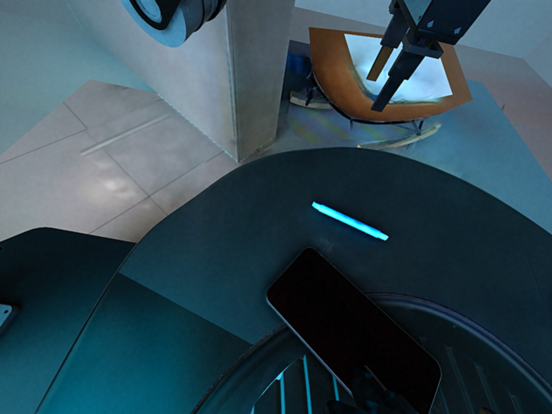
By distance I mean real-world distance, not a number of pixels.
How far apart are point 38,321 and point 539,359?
2.571 feet

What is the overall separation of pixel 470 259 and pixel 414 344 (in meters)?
0.126

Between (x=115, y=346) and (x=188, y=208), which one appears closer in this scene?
(x=115, y=346)

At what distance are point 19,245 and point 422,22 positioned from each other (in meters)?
0.866

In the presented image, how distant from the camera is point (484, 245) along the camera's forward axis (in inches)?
8.67

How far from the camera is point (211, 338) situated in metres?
0.149

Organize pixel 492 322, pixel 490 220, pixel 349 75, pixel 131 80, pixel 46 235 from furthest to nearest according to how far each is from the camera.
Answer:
1. pixel 131 80
2. pixel 349 75
3. pixel 46 235
4. pixel 490 220
5. pixel 492 322

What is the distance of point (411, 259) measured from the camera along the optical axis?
0.660ft

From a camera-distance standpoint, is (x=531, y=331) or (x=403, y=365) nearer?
(x=403, y=365)

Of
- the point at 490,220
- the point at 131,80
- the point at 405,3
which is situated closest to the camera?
the point at 405,3

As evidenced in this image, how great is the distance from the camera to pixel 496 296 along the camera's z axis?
19.3 centimetres

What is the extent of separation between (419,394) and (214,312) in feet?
0.540

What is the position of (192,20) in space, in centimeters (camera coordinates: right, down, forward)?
(-8.8, -19.7, 20.3)

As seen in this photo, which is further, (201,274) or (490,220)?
(490,220)

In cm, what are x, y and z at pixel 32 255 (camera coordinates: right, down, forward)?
(-59.2, 11.7, 46.7)

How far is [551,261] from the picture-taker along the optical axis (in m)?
0.221

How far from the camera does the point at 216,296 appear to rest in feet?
0.534

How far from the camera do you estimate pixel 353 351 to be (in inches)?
5.86

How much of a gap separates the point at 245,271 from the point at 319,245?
7.8 cm

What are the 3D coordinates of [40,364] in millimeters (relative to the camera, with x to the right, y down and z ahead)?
(-465, 310, 379)

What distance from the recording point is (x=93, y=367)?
0.436ft

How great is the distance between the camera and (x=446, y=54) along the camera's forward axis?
3.234ft

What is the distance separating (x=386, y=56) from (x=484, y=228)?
27.4 cm
